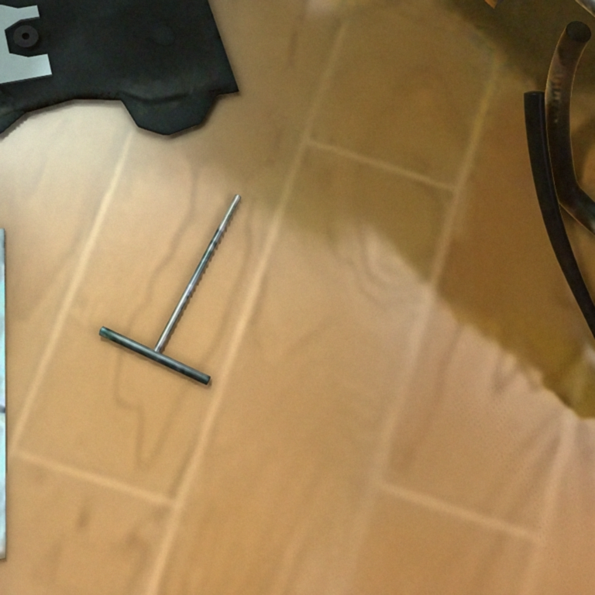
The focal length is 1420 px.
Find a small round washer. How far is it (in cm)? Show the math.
Pixel: (26, 45)
Edge pixels: (13, 37), (37, 37)
Size in pixels = 37 - 13 = 24 px
True size ≈ 2.2 cm
Depth = focal length × true size / size in pixels = 1420 × 2.2 / 24 = 130.2 cm
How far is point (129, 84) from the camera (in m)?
1.28
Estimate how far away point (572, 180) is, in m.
1.27
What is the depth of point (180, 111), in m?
1.27
